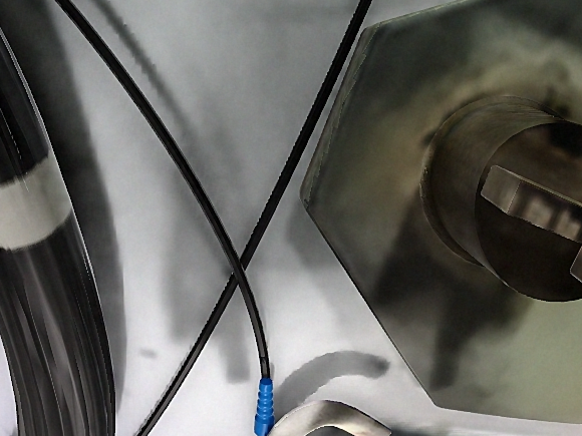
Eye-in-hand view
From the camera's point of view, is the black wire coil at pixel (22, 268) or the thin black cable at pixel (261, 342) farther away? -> the thin black cable
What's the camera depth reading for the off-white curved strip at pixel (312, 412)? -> 14.3 centimeters
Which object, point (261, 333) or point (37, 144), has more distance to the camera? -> point (261, 333)
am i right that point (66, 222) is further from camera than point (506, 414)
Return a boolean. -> false
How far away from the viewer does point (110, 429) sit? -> 13.5 centimeters
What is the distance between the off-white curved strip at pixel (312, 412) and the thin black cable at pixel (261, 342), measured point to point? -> 2.6 centimeters
